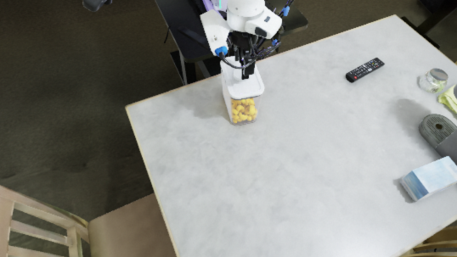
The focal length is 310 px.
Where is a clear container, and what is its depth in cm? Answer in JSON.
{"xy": [248, 107], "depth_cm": 93.5}
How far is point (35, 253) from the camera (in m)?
0.819
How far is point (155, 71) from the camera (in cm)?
213.6
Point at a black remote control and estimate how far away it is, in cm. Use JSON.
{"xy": [363, 70], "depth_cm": 114.2}
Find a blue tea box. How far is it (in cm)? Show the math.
Location: (425, 180)
Opposite edges: (426, 164), (438, 192)
Span in the image = sqrt((438 - 426)^2 + (192 - 164)^2) = 30 px
Real span: about 8.7 cm
Distance from the camera = focal length * real span / span in the image = 310 * 8.7 / 30 = 89.9 cm
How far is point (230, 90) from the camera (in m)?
0.893
